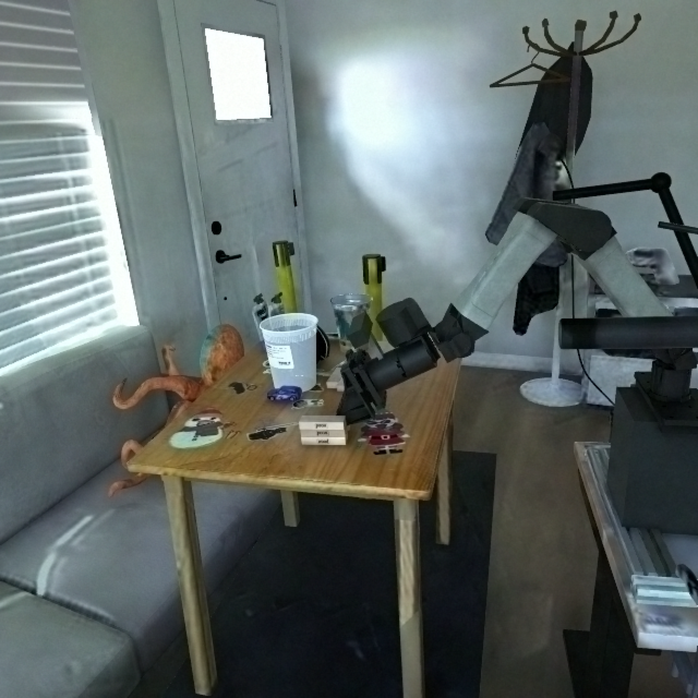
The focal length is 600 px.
[INFO] the barrier post at pixel [283, 253] camera range: 2.55 m
[INFO] camera range to the translucent plastic cup at pixel [300, 337]: 1.16 m
[INFO] point [354, 383] depth value: 0.98 m
